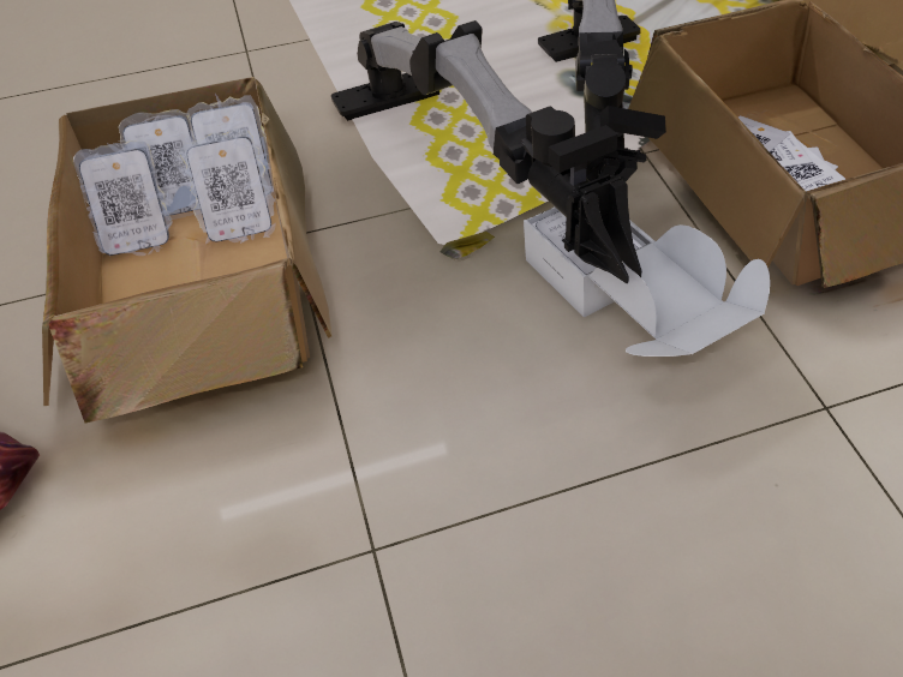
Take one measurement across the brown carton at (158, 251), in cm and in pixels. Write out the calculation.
True span ~ 33.3 cm
Edges: (47, 273), (306, 223)
Apparent span = sqrt((306 - 47)**2 + (273 - 223)**2) = 264 px
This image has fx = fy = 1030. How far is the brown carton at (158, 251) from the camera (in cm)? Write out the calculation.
Depth = focal length * true span / apparent span = 1030 * 33.3 / 264 = 129.9 cm
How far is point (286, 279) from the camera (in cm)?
130.6
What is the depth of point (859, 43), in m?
1.700
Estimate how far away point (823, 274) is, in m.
1.433
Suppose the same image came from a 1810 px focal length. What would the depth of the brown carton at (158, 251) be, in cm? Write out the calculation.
Depth = focal length * true span / apparent span = 1810 * 33.3 / 264 = 228.3 cm
